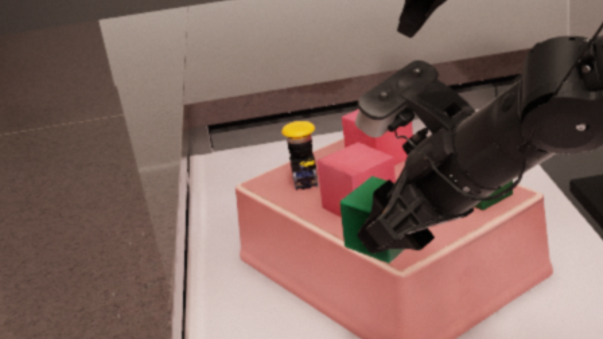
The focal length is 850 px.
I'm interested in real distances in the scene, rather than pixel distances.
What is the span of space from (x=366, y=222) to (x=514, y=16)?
3.000ft

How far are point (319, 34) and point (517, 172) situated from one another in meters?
0.999

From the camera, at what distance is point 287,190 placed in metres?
0.994

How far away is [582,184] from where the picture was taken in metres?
1.131

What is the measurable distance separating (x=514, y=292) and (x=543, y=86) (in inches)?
17.00

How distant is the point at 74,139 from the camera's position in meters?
1.249

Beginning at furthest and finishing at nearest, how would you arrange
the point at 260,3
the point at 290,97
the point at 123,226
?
the point at 260,3, the point at 290,97, the point at 123,226

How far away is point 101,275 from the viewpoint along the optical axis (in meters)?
0.892

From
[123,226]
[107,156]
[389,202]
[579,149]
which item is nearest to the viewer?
[579,149]

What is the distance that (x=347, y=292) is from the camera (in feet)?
2.909

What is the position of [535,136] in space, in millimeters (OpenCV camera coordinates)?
(151, -21, 546)

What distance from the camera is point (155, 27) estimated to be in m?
1.741

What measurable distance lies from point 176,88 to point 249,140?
0.477 ft

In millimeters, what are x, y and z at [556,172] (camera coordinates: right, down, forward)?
(445, 6, 1466)

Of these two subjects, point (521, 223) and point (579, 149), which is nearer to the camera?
point (579, 149)

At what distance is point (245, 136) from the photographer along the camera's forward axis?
4.518 ft

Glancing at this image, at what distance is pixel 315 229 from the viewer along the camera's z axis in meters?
0.908

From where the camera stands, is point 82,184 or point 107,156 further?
point 107,156

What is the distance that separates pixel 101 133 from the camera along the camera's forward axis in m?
1.254

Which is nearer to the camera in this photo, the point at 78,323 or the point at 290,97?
the point at 78,323

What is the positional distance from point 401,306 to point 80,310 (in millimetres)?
315

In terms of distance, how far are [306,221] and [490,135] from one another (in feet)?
1.244

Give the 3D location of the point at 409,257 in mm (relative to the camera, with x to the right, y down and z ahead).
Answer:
(107, 87, 830)
